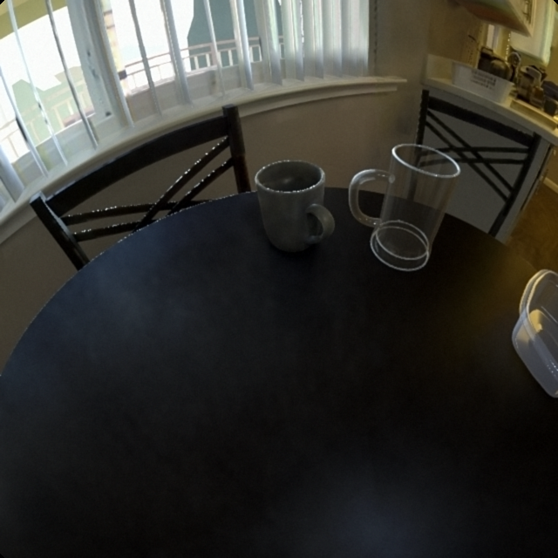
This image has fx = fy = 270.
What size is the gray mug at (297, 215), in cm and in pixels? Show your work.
True size ≈ 12.9 cm
Edges: (286, 160), (304, 249)
Size in pixels = √((304 − 286)² + (249 − 160)²) = 91 px
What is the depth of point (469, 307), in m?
0.31
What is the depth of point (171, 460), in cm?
21.6
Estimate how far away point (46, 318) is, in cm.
33.4
